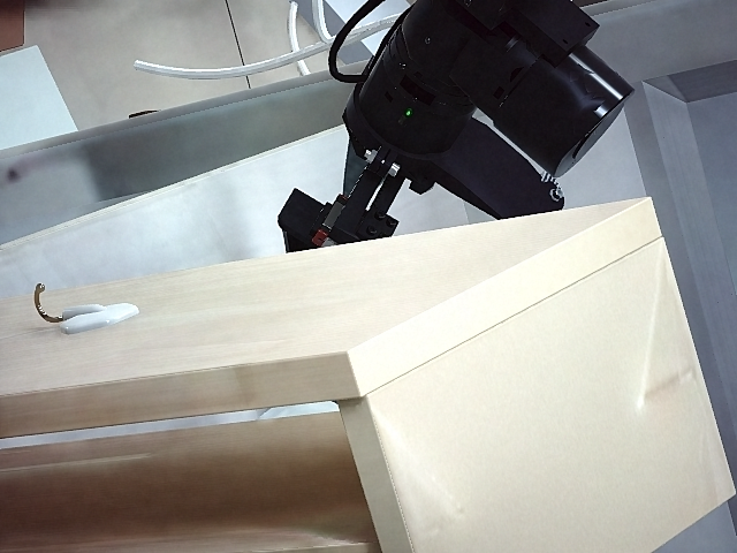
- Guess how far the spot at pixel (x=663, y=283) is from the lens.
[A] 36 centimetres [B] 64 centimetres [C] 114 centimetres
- C
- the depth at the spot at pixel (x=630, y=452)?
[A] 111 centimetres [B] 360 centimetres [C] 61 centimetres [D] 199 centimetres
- A
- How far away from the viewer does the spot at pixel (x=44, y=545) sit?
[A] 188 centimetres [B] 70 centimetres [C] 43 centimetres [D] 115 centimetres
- D
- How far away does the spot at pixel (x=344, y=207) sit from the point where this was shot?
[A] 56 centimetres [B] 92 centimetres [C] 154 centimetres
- C
